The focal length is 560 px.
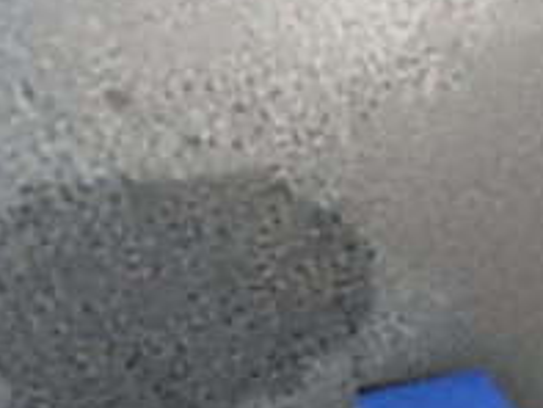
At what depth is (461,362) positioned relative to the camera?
0.420ft

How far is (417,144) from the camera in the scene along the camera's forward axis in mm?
113

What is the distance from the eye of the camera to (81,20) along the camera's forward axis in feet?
0.365

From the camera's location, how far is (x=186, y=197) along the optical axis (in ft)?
0.395

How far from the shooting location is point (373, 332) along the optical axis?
5.00 inches

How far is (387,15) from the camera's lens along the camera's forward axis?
0.105 m

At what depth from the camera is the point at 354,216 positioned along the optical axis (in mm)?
119

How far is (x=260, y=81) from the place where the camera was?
0.366ft
